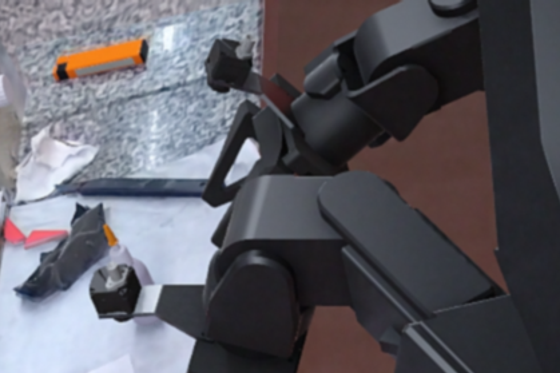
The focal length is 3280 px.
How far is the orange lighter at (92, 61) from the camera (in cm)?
273.9
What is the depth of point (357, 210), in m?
1.973
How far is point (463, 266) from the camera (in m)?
1.921
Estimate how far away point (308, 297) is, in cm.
201.6
